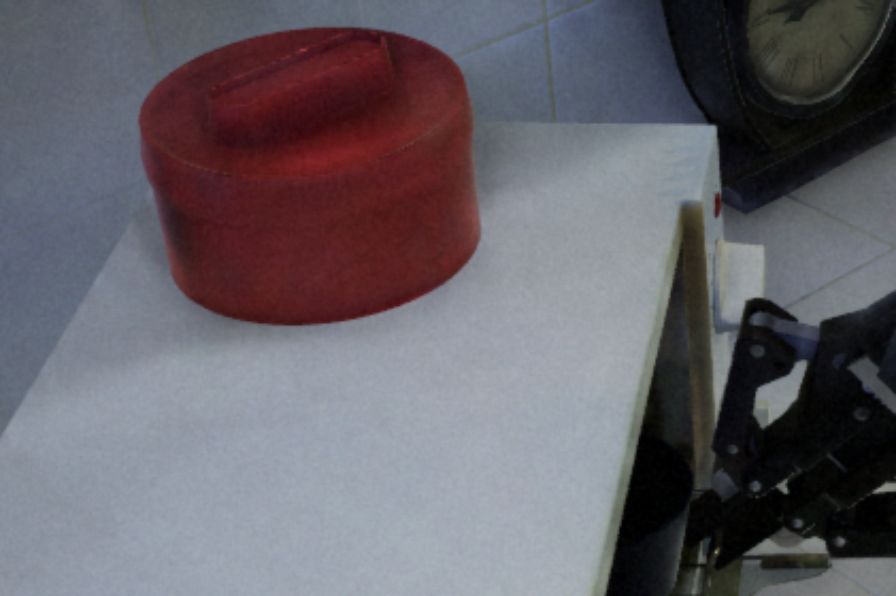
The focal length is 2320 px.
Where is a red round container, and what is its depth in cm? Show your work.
Pixel: (382, 139)
Edges: (153, 194), (474, 158)
Span in the image = √((474 - 153)² + (194 - 158)²) = 323 px
Physical span ≈ 11.4 cm
Depth = focal length × physical span / span in the image = 2320 × 11.4 / 323 = 81.9 cm
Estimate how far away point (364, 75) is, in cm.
84.5
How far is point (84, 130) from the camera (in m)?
1.05
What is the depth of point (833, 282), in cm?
123.2
